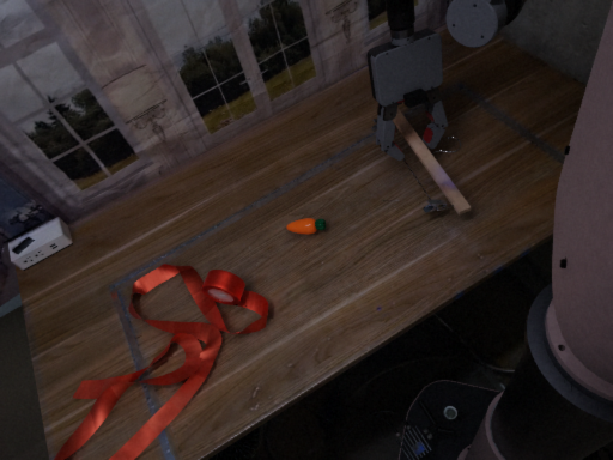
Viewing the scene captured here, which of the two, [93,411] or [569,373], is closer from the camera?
[569,373]

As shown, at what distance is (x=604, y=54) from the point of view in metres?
0.286

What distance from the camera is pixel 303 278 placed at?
103.9 centimetres

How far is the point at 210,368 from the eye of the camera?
949mm

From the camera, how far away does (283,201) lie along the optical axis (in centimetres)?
117.4

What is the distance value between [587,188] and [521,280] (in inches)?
66.87

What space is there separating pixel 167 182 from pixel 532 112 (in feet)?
3.172

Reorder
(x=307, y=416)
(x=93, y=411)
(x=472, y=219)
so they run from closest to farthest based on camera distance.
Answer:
(x=93, y=411)
(x=472, y=219)
(x=307, y=416)

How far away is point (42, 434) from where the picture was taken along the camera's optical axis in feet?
6.144

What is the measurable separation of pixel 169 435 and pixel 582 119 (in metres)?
0.866

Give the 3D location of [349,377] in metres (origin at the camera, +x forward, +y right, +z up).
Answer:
(1.771, 0.159, -0.553)

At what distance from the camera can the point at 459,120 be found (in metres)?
1.218

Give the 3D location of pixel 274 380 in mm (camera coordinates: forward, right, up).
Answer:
(921, -62, -293)

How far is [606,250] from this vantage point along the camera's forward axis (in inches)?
9.24

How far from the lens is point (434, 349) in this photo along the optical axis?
1.772 metres

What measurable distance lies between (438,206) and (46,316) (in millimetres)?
936

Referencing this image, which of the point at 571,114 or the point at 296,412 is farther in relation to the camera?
the point at 296,412
